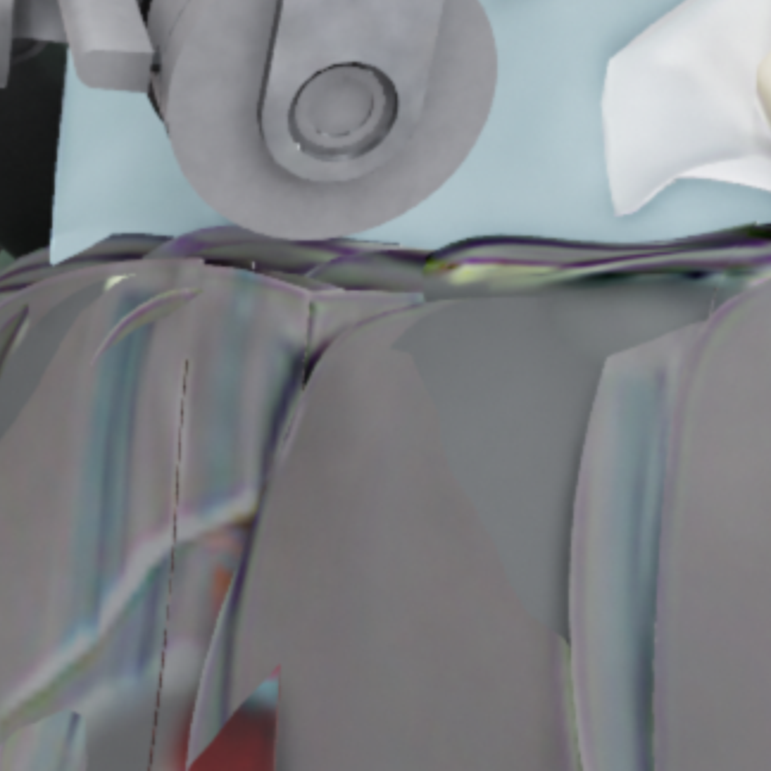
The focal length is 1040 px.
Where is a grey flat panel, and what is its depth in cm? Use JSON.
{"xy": [607, 684], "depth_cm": 39.5}
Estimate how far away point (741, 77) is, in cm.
53.1
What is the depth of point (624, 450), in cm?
43.4
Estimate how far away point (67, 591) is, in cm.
47.0
